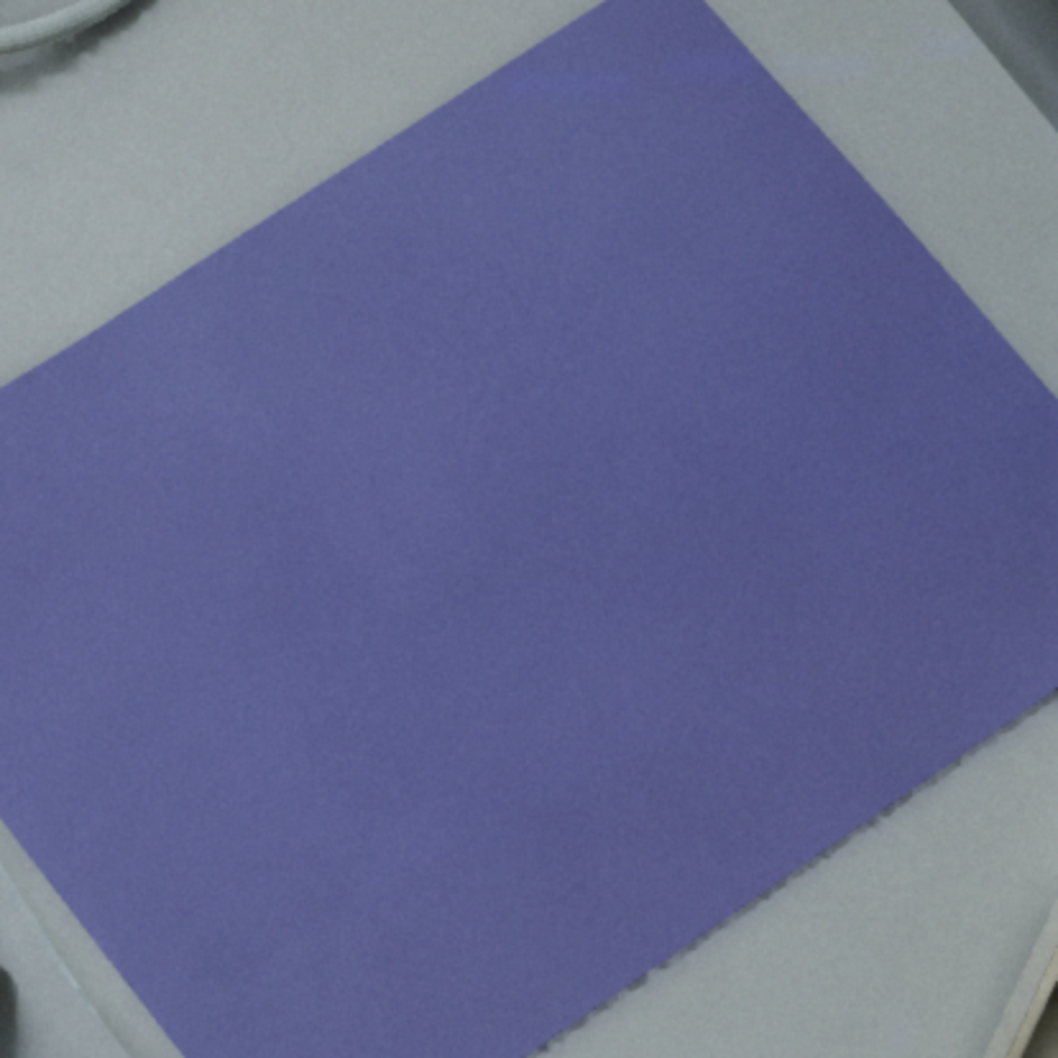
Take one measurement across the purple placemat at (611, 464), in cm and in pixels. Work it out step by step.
Actual size ~ 32.9 cm
Edges: (33, 863), (926, 248)
Apparent size = sqrt((926 - 33)**2 + (863 - 248)**2) = 1084 px
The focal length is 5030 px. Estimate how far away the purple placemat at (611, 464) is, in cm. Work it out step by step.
Depth = focal length * actual size / apparent size = 5030 * 32.9 / 1084 = 152.7 cm
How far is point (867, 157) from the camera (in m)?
1.525
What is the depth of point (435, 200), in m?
1.520
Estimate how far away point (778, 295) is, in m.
1.503
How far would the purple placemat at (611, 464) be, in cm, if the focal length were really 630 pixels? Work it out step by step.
Depth = focal length * actual size / apparent size = 630 * 32.9 / 1084 = 19.1 cm
